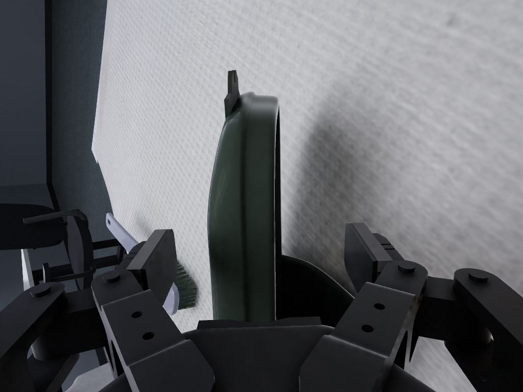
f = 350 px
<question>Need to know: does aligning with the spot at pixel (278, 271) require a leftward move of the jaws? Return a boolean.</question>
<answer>false</answer>
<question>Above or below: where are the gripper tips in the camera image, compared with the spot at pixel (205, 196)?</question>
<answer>The gripper tips appear below the spot at pixel (205, 196) in the camera image.</answer>
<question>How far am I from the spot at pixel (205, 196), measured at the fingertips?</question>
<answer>The distance from the fingertips to the spot at pixel (205, 196) is 223 millimetres.</answer>
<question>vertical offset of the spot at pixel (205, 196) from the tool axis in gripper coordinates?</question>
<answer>For the arm to point straight at the spot at pixel (205, 196), its up/down shift in the tool frame is 45 millimetres down.</answer>
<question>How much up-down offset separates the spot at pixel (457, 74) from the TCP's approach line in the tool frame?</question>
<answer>Relative to where the jaws point in the wrist view, the spot at pixel (457, 74) is 72 millimetres up.</answer>
